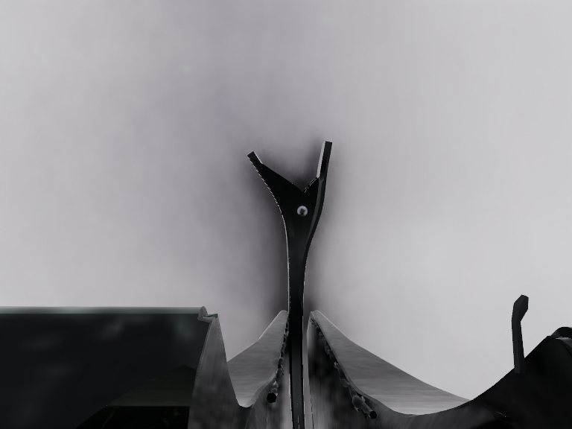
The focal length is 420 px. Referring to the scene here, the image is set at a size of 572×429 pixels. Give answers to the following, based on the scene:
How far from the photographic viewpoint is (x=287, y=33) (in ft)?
0.41

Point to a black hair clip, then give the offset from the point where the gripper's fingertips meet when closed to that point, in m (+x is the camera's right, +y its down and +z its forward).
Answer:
(302,232), offset (0.001, -0.023, -0.006)

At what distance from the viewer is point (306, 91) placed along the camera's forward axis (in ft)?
0.42

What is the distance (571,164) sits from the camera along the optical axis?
0.13 m

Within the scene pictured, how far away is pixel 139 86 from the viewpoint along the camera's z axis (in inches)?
4.95

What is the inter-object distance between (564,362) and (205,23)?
0.422 feet

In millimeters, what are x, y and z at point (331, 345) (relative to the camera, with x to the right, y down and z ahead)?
(10, 27, 86)

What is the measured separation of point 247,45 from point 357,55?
33mm

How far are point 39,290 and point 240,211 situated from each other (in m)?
0.07

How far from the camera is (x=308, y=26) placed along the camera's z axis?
0.12 m

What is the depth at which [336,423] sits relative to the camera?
7.8 cm

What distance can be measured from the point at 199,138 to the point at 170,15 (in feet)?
0.12

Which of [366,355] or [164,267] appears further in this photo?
[164,267]

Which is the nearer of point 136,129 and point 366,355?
point 366,355

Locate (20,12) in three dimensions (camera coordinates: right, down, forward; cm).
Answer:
(-7.9, -6.0, 12.3)

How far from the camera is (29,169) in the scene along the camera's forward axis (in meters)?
0.13

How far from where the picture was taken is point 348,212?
13.1 cm
